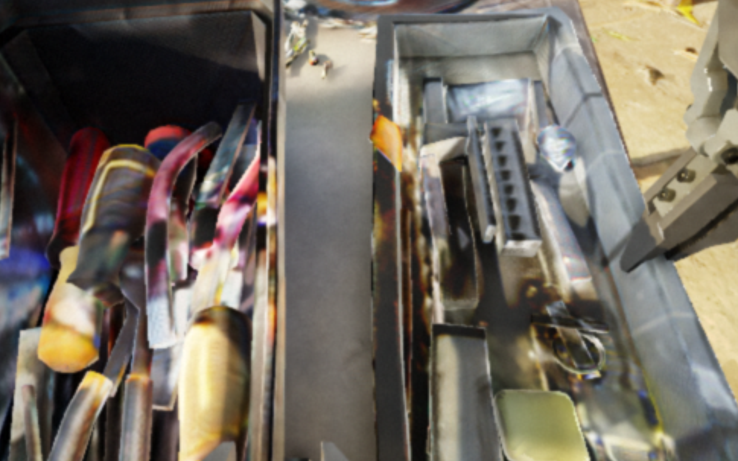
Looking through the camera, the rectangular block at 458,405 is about 203 mm away.
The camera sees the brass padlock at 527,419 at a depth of 197 mm.
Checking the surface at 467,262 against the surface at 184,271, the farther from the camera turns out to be the surface at 467,262.
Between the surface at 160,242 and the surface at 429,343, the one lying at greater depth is the surface at 429,343.
